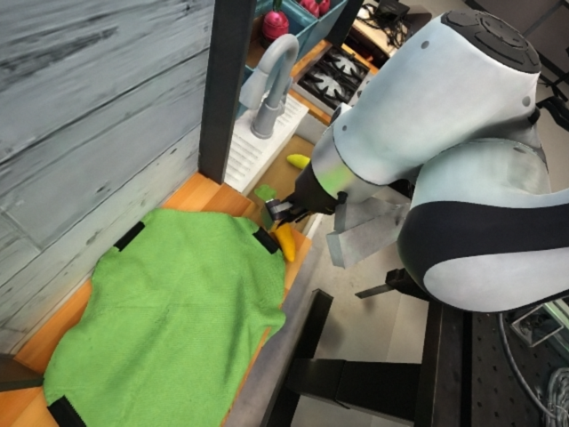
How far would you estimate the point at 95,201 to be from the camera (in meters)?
0.277

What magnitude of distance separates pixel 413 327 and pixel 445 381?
3.224 feet

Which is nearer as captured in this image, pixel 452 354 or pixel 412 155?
pixel 412 155

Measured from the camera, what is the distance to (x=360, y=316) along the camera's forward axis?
3.593 feet

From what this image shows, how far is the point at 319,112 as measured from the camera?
675 millimetres

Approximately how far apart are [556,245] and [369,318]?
1.082 m

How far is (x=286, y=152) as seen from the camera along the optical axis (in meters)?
0.707

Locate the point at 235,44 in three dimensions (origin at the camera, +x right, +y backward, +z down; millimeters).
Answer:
(-50, -272, -173)

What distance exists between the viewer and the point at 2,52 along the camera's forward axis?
13.6 cm

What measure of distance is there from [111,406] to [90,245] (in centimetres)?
18.0

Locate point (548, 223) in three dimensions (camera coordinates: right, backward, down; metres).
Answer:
(0.138, -0.134, 0.005)

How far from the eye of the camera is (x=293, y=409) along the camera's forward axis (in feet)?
2.681

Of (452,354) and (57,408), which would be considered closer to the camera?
(57,408)

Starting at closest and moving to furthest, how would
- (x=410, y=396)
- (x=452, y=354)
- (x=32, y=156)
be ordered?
(x=32, y=156) < (x=452, y=354) < (x=410, y=396)

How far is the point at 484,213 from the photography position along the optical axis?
0.515ft

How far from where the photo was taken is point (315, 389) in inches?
26.29

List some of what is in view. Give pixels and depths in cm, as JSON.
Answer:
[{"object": "gray faucet", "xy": [254, 96], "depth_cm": 39.5}, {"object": "green towel", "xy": [116, 353], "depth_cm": 32.5}, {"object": "grey cable", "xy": [540, 406], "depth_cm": 31.4}]

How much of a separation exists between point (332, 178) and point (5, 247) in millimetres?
279
